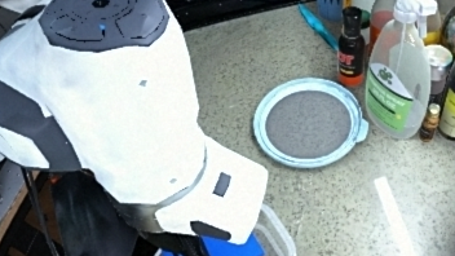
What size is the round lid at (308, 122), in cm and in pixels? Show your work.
True size ≈ 19.0 cm
Opposite edges: (261, 146), (355, 99)
Size in the image = √((355 − 261)² + (146 − 99)²) = 105 px
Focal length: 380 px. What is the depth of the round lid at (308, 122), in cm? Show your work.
Depth = focal length × true size / size in the image = 380 × 19.0 / 105 = 68.8 cm
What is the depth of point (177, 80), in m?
0.202
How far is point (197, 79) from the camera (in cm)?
76.4
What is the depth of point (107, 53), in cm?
16.3
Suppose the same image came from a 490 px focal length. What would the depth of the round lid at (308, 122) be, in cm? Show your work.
Depth = focal length × true size / size in the image = 490 × 19.0 / 105 = 88.7 cm
